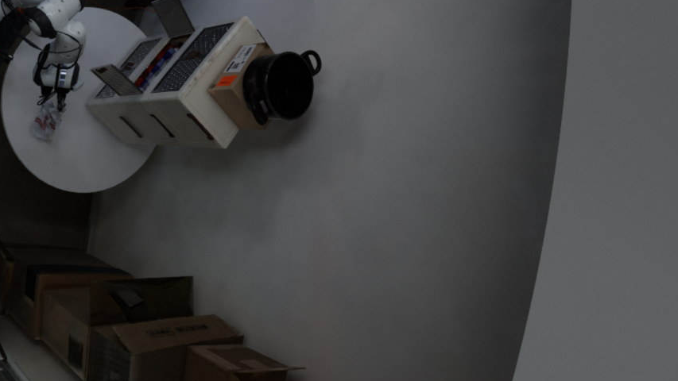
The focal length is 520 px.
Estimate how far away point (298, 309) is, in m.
1.985
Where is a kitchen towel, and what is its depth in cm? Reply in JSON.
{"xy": [45, 124], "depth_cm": 205.5}
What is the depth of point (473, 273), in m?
1.568
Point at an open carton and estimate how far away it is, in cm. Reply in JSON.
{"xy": [122, 371], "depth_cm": 174.3}
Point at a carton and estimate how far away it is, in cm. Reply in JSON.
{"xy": [211, 372], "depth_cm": 179.1}
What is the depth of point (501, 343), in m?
1.480
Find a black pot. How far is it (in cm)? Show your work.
Pixel: (278, 75)
Edges: (278, 54), (288, 120)
Size in the image = √((288 − 278)² + (120 − 54)²) = 67 px
Real size ≈ 24.1 cm
Distance from the camera = focal length × real size ÷ size in the image = 520 × 24.1 ÷ 67 = 187.0 cm
